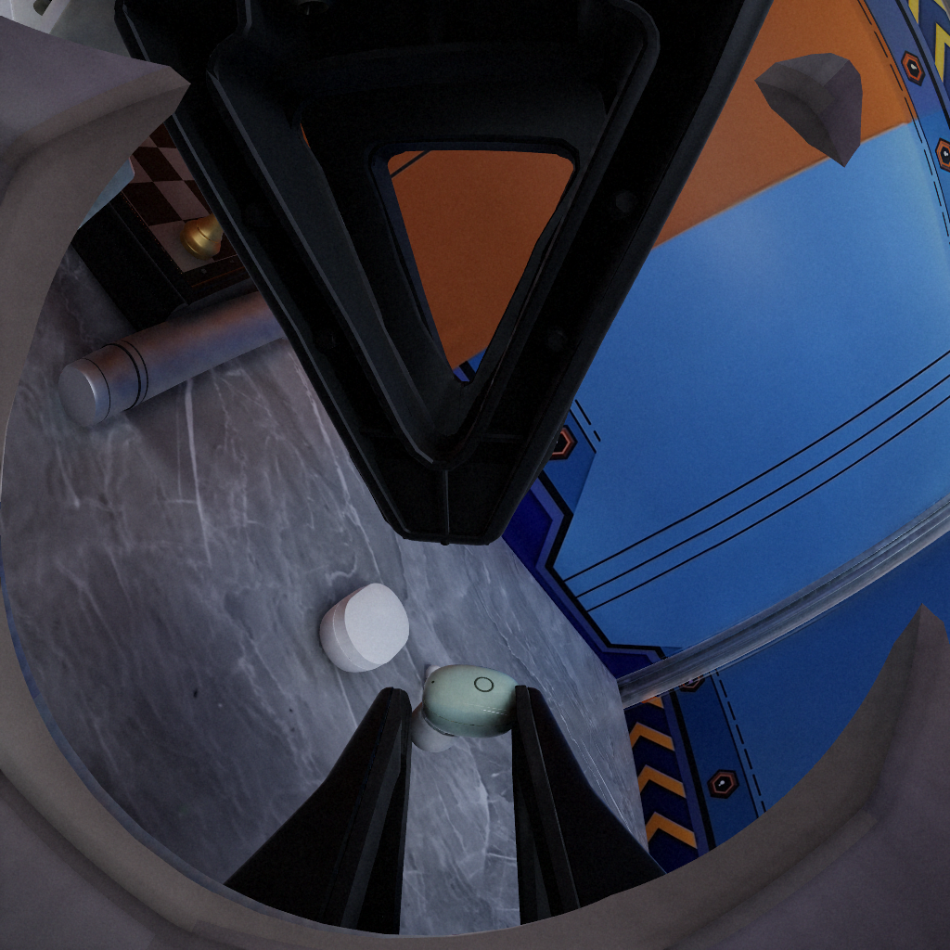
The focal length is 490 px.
**Question:** Measure the width of the white charging case at (382,628) from the image.
**Answer:** about 4.1cm

**Question:** Say which is more distant from the camera: the silver microphone at (185,339) or the green earbud at (485,712).
**Answer:** the silver microphone

**Question:** Please compute the straight-line distance between the white charging case at (382,628) and the green earbud at (485,712).
**Answer:** about 17.3cm

